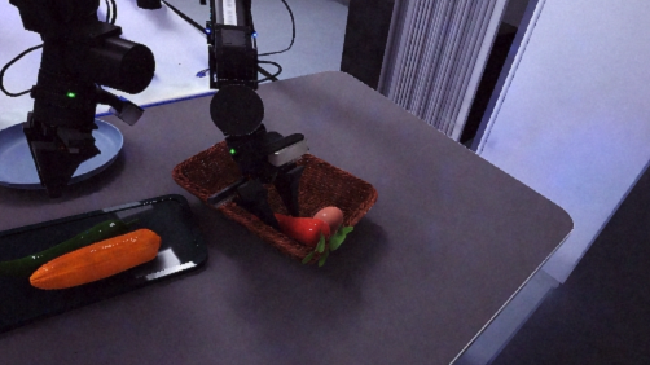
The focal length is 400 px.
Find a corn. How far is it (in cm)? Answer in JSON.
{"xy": [89, 264], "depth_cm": 49.0}
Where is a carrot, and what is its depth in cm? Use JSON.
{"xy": [319, 227], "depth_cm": 56.2}
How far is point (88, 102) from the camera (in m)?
0.490
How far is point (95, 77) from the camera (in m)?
0.468
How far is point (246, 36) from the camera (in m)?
0.548
